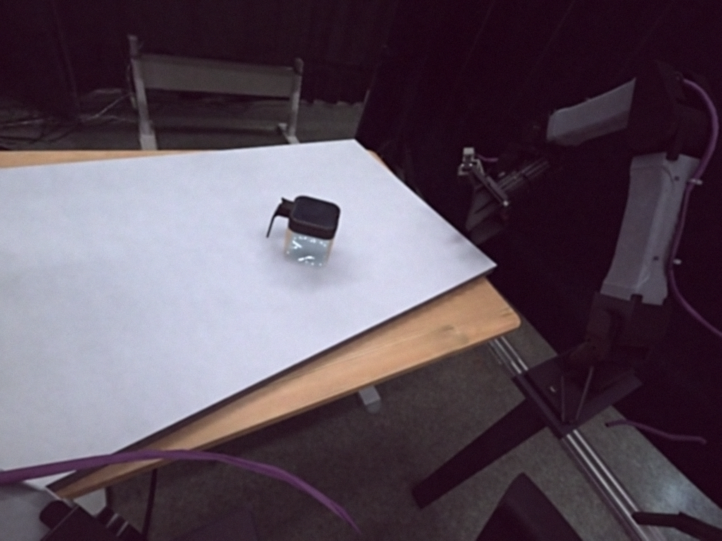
**Question:** Does the spot at (70, 430) sit beyond the 8.4 inches mark from the camera?
[a] No
[b] Yes
**Answer:** [b] Yes

**Question:** The spot at (474, 527) further away than the clear glass jar at (314, 215)?
[a] Yes
[b] No
**Answer:** [a] Yes

**Question:** what is distance of the spot at (185, 194) to the camera
[a] 25.7 inches
[b] 14.5 inches
**Answer:** [a] 25.7 inches

